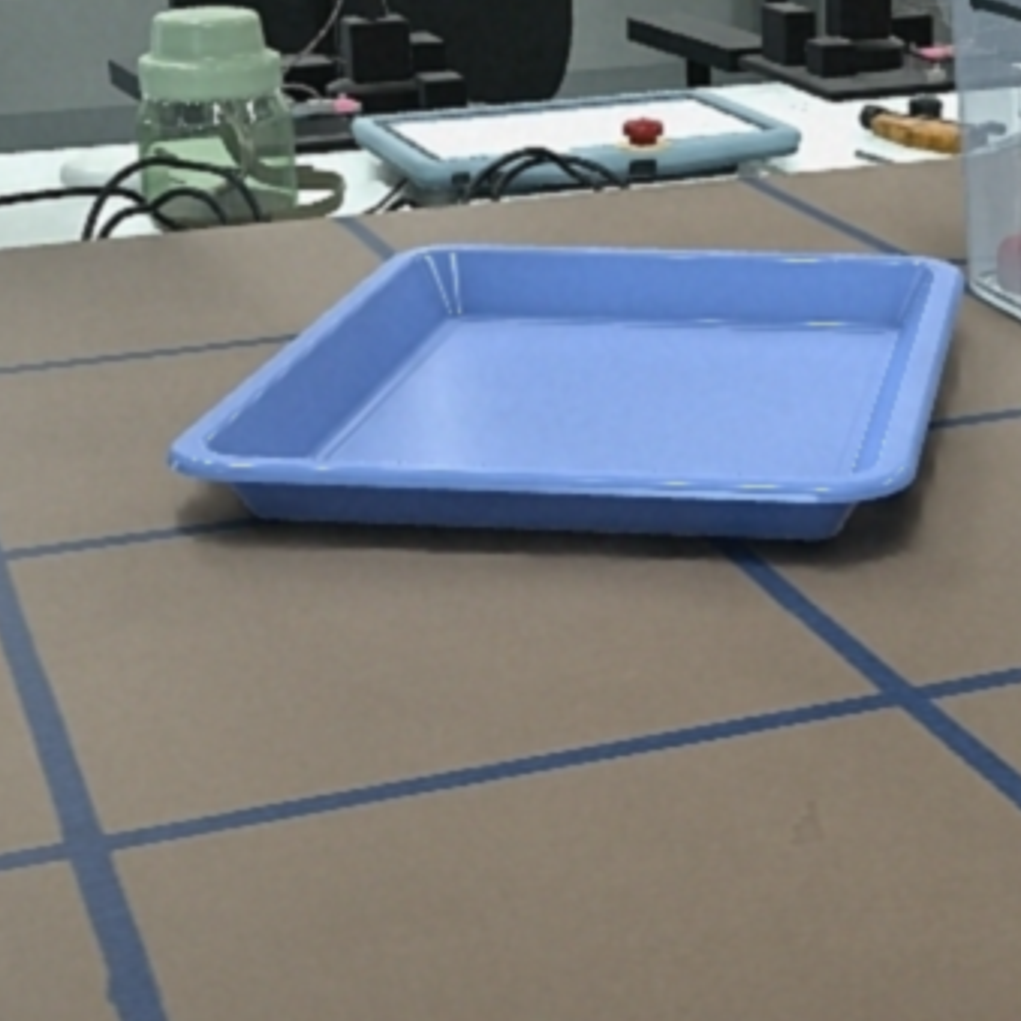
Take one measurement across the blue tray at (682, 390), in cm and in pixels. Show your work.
Physical span: about 26.6 cm
Edge pixels: (244, 382), (933, 399)
Span in pixels = sqrt((933 - 244)^2 + (399 - 382)^2) = 689 px
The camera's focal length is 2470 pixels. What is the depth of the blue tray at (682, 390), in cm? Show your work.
Depth = focal length * physical span / span in pixels = 2470 * 26.6 / 689 = 95.4 cm
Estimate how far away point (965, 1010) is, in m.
0.577
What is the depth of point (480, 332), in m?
1.128
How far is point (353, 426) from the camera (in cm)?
99.5
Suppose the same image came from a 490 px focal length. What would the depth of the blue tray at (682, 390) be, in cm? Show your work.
Depth = focal length * physical span / span in pixels = 490 * 26.6 / 689 = 18.9 cm
